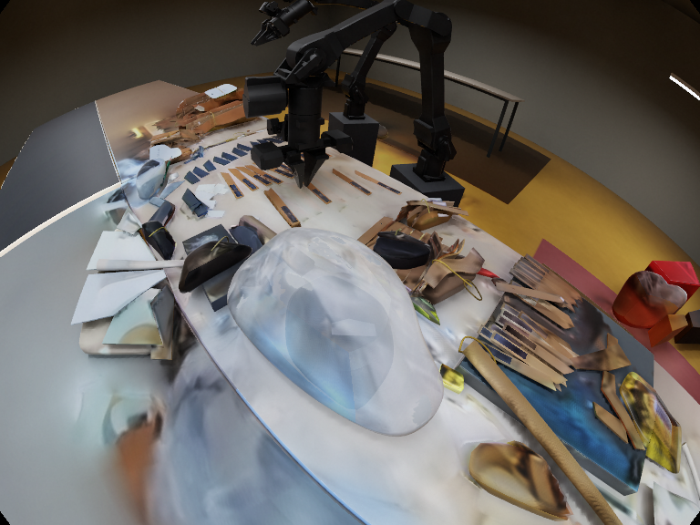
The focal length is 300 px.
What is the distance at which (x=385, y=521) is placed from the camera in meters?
0.208

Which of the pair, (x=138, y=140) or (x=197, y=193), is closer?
(x=197, y=193)

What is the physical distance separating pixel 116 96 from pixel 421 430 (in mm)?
2394

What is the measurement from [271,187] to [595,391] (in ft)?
2.246

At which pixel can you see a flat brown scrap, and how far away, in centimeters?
(609, 361), 31.2 centimeters

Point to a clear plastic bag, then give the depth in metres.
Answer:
(373, 340), 0.283 metres

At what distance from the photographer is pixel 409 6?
361 mm

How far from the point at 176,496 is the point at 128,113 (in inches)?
59.68

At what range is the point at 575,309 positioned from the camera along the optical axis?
0.402m

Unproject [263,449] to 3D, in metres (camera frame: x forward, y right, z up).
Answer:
(0.254, -0.089, -0.193)

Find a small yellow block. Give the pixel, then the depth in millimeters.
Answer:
[451,378], 319 millimeters

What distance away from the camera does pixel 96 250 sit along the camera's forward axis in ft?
1.176

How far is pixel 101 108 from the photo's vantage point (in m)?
1.149

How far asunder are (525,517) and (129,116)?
170.9cm

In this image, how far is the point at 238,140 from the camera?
2.478 ft

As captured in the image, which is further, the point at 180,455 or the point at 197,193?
the point at 197,193

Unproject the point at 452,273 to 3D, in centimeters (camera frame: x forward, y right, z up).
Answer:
(40.2, 14.5, -1.6)

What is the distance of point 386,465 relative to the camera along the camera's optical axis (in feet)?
0.830

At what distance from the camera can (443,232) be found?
54.1 centimetres

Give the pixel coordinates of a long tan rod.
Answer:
[470, 354]
